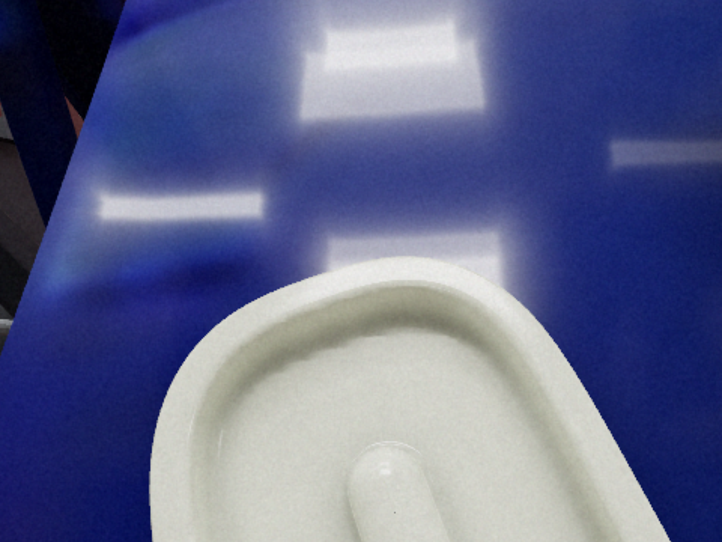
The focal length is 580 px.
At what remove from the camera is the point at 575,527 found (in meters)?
0.110

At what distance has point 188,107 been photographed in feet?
0.774

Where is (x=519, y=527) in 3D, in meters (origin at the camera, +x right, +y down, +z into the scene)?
(0.032, 0.051, 0.112)

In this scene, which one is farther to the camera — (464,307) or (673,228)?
(673,228)

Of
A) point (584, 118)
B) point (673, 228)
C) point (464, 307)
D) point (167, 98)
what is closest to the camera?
point (464, 307)

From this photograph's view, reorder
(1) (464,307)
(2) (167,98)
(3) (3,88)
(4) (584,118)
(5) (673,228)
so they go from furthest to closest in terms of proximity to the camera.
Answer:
(3) (3,88)
(2) (167,98)
(4) (584,118)
(5) (673,228)
(1) (464,307)

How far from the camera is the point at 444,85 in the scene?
0.228 m

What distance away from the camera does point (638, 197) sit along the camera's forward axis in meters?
0.192

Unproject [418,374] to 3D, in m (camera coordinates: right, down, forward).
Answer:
(0.013, 0.024, 0.130)

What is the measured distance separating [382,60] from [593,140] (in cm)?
9.0

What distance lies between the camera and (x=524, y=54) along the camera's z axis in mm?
231

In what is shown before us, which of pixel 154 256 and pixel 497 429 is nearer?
pixel 497 429

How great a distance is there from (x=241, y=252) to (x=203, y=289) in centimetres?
1.8

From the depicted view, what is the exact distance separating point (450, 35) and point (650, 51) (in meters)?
0.080

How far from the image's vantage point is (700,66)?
21.8cm

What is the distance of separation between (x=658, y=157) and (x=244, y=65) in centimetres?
16.6

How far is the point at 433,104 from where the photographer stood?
0.223 m

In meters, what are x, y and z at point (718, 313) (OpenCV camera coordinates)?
(0.109, 0.013, 0.168)

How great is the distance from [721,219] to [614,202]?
3.4 centimetres

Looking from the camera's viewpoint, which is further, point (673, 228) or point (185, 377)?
point (673, 228)

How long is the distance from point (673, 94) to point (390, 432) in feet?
0.576

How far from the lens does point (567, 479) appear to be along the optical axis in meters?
0.113

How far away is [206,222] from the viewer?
0.677 feet
